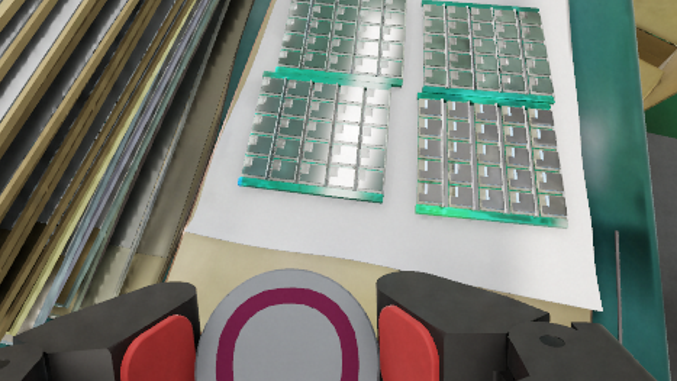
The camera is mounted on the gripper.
The range from the camera to the circuit board panel at (542, 139) is 0.332 m.
The range from the camera to the white paper sheet at (306, 216) is 0.304 m.
The range from the camera to the spot at pixel (611, 280) is 0.302 m.
The range from the camera to the spot at pixel (535, 57) is 0.368 m.
The range from the camera to the spot at pixel (531, 229) is 0.308 m.
The range from the camera to the spot at pixel (54, 322) is 0.141 m.
Along the camera's viewing axis, the spot at pixel (395, 280) is 0.166 m out.
The spot at pixel (119, 293) and the spot at pixel (621, 170) differ in depth, and the closer of them is the spot at pixel (119, 293).
